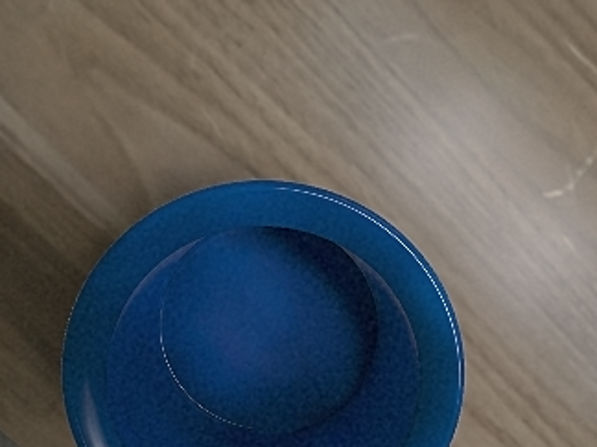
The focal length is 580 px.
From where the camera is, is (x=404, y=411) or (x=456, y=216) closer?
(x=404, y=411)

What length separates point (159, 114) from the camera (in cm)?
15.4

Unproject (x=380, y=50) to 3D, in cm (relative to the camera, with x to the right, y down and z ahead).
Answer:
(2.1, -4.4, 15.5)

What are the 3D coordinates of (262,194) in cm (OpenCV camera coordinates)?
(-0.7, -0.5, 11.1)

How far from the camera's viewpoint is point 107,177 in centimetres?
15.4

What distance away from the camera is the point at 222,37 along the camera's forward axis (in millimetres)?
153

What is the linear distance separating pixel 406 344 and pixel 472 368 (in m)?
0.05

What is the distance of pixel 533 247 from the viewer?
0.16 m

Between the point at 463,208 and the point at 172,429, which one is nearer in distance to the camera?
the point at 172,429

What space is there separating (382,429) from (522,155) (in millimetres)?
82

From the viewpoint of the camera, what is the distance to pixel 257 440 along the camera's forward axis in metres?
0.15

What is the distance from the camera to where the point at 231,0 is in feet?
0.50

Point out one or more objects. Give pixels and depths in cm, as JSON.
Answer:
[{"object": "blue bowl", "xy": [188, 411], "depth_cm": 15.3}]

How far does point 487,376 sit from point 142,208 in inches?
4.24

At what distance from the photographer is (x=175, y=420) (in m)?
0.14

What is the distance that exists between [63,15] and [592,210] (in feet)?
0.49

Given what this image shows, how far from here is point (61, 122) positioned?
0.15m
